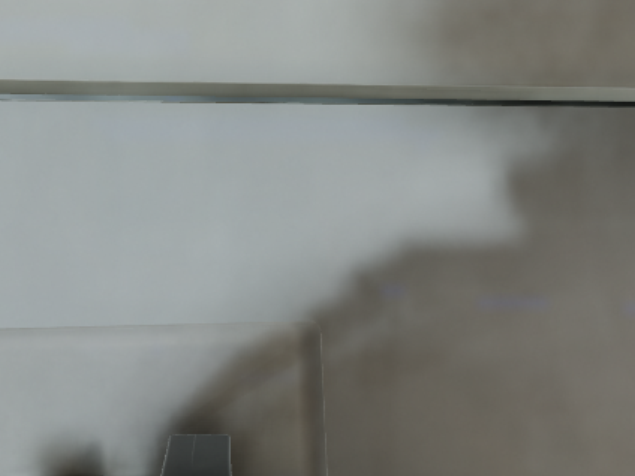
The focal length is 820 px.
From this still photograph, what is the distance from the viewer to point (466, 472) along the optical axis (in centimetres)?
18.1

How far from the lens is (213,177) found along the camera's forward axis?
0.580 feet

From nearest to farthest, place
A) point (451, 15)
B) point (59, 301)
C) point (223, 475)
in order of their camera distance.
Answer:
1. point (223, 475)
2. point (59, 301)
3. point (451, 15)

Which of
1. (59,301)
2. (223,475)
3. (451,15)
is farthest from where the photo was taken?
(451,15)

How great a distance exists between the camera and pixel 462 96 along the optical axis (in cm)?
19.1

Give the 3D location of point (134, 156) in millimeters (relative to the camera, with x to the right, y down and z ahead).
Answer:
(-39, -18, 173)

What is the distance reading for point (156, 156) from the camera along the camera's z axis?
0.17m

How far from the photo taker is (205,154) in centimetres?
17.7

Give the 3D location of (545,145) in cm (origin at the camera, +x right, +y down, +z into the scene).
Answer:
(5.2, -2.1, 19.8)

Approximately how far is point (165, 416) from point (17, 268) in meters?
0.04

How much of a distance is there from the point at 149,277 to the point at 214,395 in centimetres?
2.8

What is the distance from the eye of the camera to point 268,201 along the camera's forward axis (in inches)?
7.05

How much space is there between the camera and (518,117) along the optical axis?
0.20 meters

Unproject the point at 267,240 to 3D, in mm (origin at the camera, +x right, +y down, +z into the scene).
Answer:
(-11, 0, 178)

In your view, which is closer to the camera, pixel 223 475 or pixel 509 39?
pixel 223 475

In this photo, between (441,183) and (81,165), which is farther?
(441,183)

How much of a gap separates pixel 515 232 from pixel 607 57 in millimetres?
43

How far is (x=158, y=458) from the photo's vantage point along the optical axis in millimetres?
160

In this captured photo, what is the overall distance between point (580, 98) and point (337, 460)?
99 mm

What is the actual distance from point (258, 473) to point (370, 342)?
0.123 feet

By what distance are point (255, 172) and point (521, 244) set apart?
0.06m

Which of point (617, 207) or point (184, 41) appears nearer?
point (184, 41)

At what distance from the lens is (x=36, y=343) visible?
158mm
